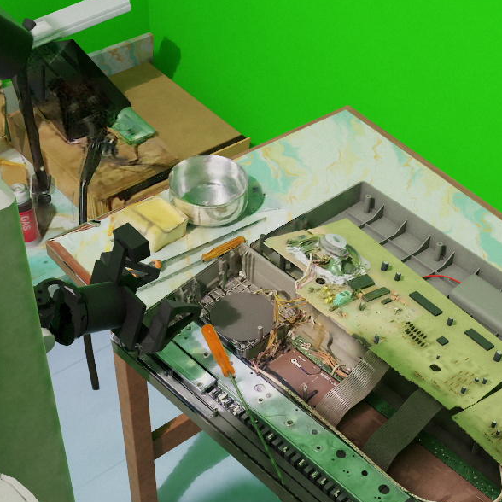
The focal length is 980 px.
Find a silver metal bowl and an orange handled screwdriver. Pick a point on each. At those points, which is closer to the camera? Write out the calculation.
Silver metal bowl: pixel (211, 182), depth ≈ 161.5 cm
Orange handled screwdriver: pixel (222, 353), depth ≈ 130.5 cm
Comparison: 130.5 < 161.5
Closer to the camera: orange handled screwdriver
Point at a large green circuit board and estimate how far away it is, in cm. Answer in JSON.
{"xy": [446, 336], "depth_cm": 134.9}
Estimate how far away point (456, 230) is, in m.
1.596
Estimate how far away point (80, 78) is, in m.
2.311
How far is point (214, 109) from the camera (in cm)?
256.0
